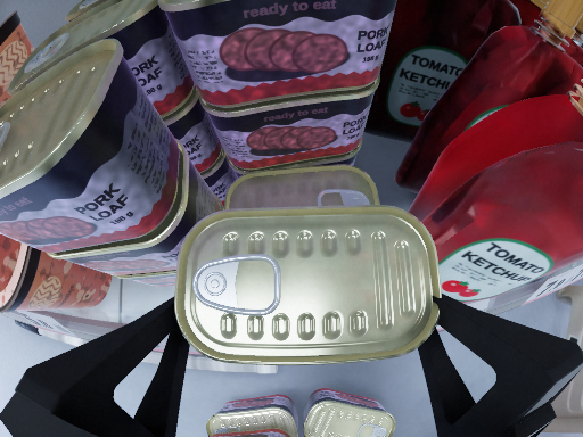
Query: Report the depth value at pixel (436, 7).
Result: 9.9 cm
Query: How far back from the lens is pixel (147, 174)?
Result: 7.7 cm
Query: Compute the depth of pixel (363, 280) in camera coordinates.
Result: 9.1 cm
